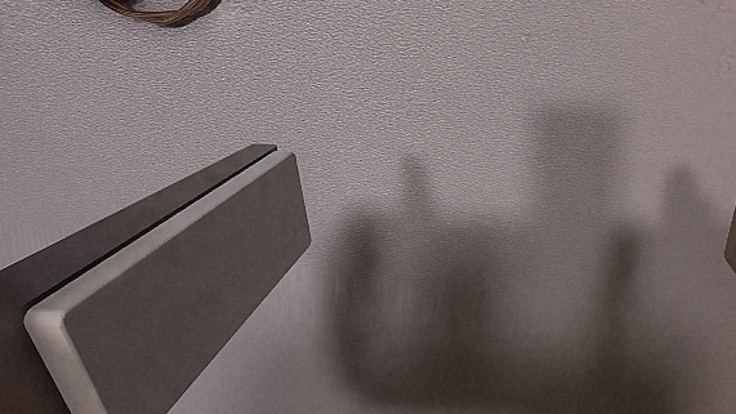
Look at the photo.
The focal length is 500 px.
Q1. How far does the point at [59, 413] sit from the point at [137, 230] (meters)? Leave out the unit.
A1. 0.019

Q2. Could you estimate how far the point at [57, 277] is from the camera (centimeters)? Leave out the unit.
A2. 5.8

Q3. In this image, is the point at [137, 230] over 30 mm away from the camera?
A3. Yes

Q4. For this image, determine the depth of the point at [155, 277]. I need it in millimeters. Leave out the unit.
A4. 63

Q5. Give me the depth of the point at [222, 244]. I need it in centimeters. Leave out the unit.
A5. 7.5

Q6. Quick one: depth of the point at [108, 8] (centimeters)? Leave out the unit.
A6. 18.9

